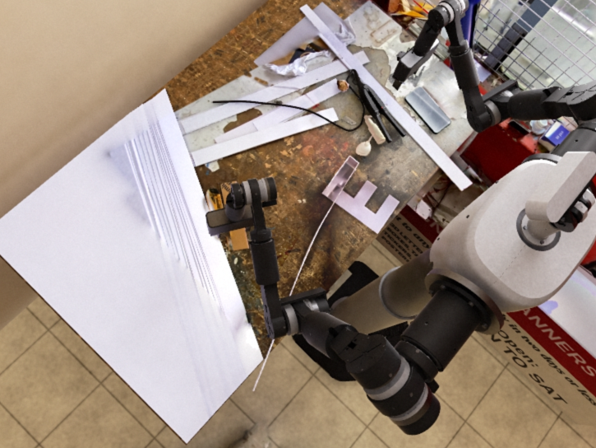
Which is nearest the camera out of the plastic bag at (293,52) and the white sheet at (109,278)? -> the white sheet
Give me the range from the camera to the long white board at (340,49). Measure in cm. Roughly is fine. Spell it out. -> one hundred eighty-seven centimetres
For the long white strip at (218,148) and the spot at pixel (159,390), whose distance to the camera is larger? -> the long white strip at (218,148)
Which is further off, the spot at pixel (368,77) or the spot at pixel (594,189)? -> the spot at pixel (368,77)
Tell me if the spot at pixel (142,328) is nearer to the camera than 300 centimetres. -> yes
